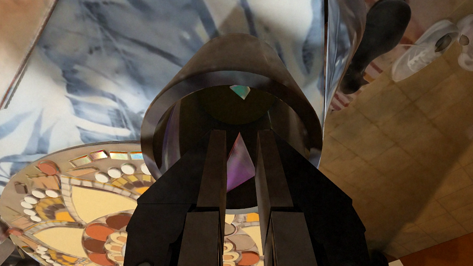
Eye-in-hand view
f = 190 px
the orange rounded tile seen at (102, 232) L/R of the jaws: left
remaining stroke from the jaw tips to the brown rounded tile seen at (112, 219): 85 millimetres
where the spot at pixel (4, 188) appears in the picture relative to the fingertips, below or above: below
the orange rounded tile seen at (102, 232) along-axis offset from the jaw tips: 85 millimetres
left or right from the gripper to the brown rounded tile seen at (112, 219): left
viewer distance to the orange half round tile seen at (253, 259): 332 millimetres
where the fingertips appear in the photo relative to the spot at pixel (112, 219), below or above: above
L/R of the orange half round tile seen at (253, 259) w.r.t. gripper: right
